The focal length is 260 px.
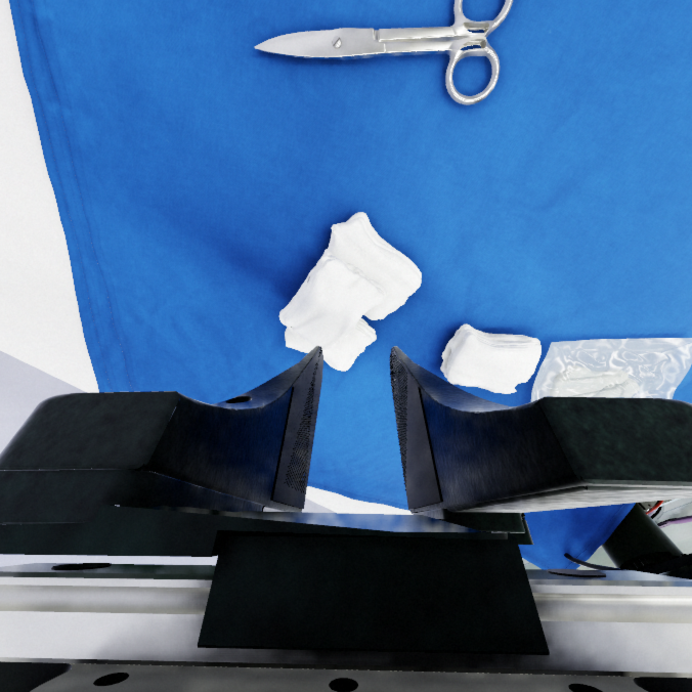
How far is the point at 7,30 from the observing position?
0.507 ft

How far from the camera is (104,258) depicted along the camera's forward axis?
0.706 feet

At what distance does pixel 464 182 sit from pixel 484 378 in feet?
0.507

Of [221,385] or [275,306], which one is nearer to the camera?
[275,306]

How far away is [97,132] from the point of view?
0.174m

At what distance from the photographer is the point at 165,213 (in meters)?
0.198

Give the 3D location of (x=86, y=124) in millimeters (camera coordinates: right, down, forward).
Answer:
(-171, -147, 172)

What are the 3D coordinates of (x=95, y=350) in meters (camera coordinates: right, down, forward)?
(-0.250, 0.004, 0.266)

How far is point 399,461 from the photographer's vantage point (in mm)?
325

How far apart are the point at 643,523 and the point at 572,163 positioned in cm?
38.3

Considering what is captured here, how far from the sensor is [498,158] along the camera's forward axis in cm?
16.8

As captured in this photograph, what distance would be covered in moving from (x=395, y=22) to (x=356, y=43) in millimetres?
25

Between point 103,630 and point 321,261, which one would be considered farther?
point 321,261

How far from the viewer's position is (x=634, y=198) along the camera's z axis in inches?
6.87

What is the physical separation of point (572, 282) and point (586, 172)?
7.7 cm

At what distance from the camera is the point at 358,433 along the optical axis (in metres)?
0.304
